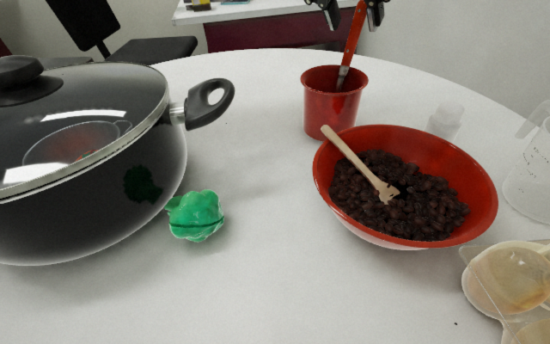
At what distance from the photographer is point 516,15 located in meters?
0.527

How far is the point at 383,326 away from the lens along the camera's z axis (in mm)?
200

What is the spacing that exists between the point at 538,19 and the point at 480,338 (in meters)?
0.631

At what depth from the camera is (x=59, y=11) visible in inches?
48.19

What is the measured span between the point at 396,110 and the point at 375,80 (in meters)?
0.117

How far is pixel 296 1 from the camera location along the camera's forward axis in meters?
1.098

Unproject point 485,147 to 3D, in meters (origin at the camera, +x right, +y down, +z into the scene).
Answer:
(0.289, -0.034, 0.345)

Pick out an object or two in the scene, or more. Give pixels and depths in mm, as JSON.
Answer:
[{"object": "black pot", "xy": [155, 161], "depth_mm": 247}, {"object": "spoon", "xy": [343, 70], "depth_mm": 358}, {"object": "red bowl", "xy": [483, 199], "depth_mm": 222}]

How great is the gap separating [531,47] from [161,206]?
0.744 m

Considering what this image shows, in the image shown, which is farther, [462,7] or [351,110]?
[462,7]

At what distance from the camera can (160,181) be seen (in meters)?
0.259

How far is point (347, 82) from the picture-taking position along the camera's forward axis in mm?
376

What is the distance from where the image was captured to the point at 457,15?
26.04 inches

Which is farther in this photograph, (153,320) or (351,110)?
(351,110)

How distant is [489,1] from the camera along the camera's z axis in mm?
576

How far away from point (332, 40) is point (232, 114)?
0.944m

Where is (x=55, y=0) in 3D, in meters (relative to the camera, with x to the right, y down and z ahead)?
(-1.045, -0.816, 1.200)

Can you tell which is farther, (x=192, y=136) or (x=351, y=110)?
(x=192, y=136)
